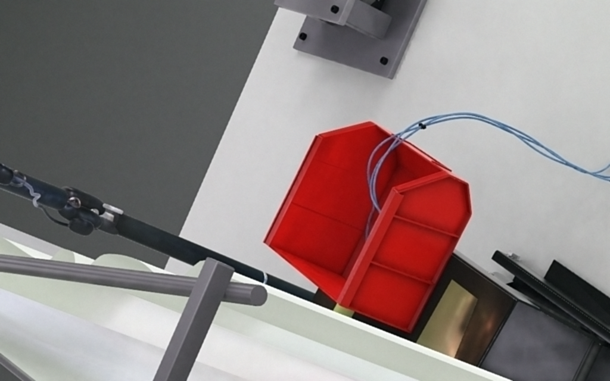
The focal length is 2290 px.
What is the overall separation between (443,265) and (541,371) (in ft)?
1.04

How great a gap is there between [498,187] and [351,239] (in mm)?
394

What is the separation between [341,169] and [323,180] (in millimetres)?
31

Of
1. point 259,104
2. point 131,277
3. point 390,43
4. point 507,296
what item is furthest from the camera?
point 259,104

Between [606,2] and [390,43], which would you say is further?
[390,43]

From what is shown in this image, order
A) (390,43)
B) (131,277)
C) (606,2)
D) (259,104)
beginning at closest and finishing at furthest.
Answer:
(131,277)
(606,2)
(390,43)
(259,104)

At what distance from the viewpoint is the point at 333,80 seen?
4.00m

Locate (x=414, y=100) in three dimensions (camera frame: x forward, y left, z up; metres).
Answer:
(3.796, -0.181, 0.148)

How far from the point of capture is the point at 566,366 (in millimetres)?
3271

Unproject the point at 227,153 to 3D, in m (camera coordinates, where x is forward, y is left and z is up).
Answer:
(4.195, 0.142, 0.068)

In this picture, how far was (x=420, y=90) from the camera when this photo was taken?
12.442 feet

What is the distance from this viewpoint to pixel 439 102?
12.268 ft

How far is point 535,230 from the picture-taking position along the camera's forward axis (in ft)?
11.28

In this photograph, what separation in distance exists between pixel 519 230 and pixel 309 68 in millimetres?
744

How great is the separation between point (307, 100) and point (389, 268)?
105.4cm

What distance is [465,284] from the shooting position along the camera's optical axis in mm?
3039

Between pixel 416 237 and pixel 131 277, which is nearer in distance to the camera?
pixel 131 277

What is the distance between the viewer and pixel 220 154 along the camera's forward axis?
421.3cm

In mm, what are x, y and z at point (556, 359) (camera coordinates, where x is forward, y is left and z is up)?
(3292, -361, -243)

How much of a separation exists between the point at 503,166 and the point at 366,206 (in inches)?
15.48

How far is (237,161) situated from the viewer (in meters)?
4.16

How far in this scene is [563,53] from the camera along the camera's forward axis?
353.2cm

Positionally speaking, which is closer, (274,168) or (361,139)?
(361,139)
